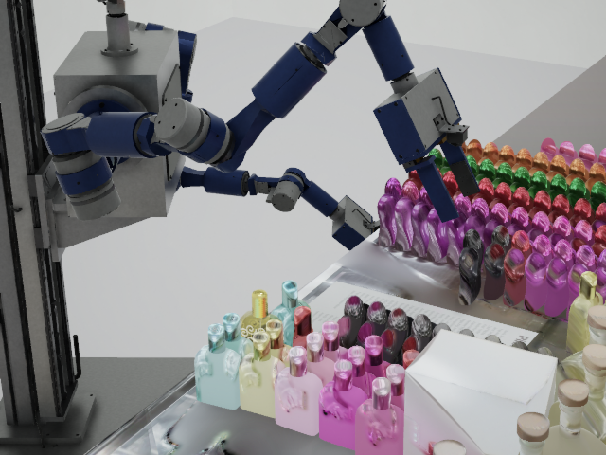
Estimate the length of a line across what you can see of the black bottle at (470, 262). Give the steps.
Actual size ≈ 10.6 cm
Edges: (467, 304), (473, 235)
Apparent size = sqrt((473 - 467)^2 + (304 - 235)^2) = 69 px
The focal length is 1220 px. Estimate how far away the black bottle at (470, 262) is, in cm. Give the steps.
Depth = focal length * actual size / apparent size = 1220 * 10.6 / 69 = 187.4 cm
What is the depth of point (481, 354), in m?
1.410
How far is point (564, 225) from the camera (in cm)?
183.4
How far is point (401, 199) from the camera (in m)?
1.968
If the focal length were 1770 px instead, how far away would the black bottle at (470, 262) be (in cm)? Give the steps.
Depth = focal length * actual size / apparent size = 1770 * 10.6 / 69 = 271.9 cm
